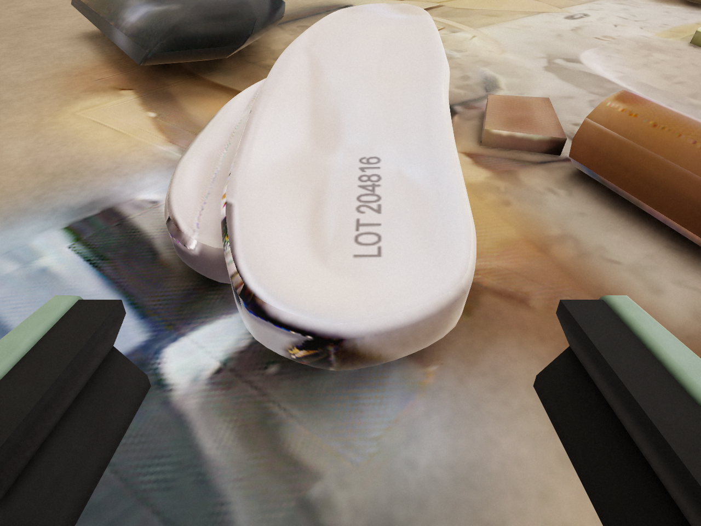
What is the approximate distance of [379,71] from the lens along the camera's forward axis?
21.5 centimetres

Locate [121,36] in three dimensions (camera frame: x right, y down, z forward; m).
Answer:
(-0.161, -0.159, 0.291)

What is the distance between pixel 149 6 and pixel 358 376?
298 mm

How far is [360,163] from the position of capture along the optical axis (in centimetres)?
15.5

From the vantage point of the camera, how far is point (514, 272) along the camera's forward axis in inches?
6.69

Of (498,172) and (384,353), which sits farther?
(498,172)

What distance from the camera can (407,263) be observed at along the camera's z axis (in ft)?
0.37

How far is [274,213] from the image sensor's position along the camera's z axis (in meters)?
0.13

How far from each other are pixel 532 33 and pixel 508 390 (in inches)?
15.09

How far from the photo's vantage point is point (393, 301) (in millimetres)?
99

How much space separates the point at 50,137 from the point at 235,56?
164 mm

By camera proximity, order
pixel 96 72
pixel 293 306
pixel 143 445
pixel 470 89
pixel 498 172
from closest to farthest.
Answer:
pixel 293 306 → pixel 143 445 → pixel 498 172 → pixel 470 89 → pixel 96 72

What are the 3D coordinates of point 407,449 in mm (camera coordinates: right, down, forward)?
(17, 54, 120)

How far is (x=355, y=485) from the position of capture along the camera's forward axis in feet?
0.37

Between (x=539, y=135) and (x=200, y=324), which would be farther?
(x=539, y=135)

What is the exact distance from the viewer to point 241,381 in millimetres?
136

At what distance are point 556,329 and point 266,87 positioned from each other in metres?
0.16

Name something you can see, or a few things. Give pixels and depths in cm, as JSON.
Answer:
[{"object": "orange-brown cylinder", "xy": [630, 132], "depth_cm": 18.3}]
